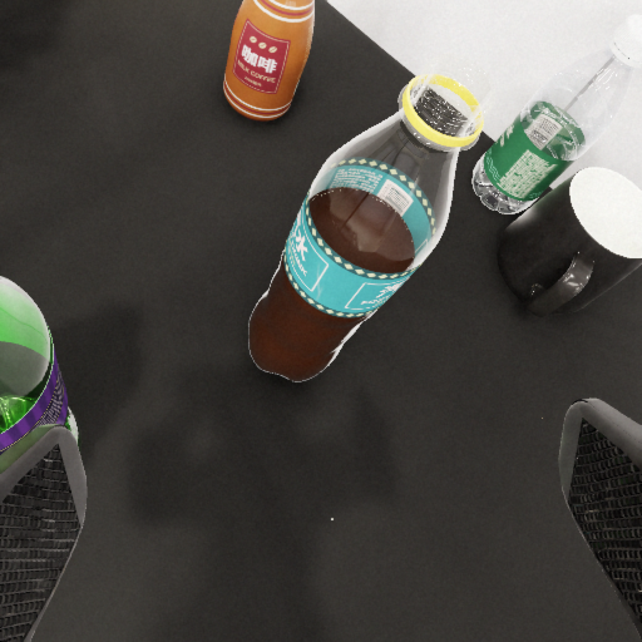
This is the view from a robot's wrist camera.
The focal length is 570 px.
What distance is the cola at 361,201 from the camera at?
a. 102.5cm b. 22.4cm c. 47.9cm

b.

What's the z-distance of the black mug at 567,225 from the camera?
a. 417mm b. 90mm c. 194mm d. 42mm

a.

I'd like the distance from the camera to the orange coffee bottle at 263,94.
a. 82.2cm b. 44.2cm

b.

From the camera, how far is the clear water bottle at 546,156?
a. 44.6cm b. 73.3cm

a.

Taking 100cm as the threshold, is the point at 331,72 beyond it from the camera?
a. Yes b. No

b.

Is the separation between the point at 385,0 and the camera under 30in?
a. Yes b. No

a.

